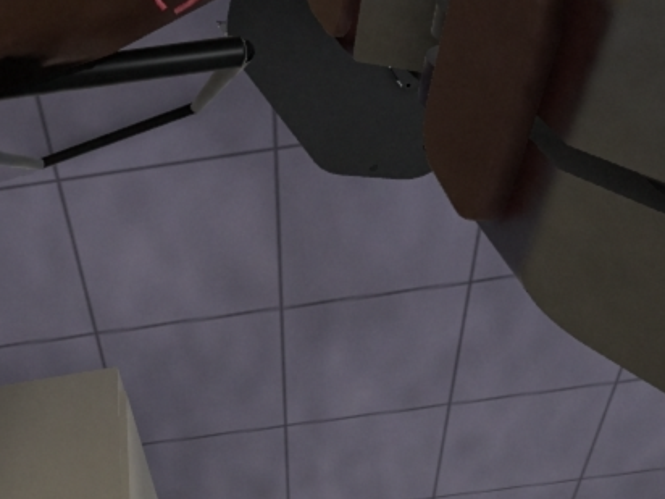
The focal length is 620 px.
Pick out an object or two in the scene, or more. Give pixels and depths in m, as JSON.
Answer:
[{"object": "folded black stand", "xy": [223, 55], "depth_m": 0.549}]

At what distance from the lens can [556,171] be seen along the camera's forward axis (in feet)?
0.220

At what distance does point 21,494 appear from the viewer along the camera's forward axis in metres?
1.311

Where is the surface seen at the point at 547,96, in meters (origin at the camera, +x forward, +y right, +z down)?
(0.067, 0.019, -0.016)

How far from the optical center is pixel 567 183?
67mm

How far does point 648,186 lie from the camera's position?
0.217 ft

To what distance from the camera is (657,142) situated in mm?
60

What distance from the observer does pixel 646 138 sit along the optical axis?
0.061m

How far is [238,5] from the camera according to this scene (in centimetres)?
82.2

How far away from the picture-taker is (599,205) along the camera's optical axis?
6.6 cm
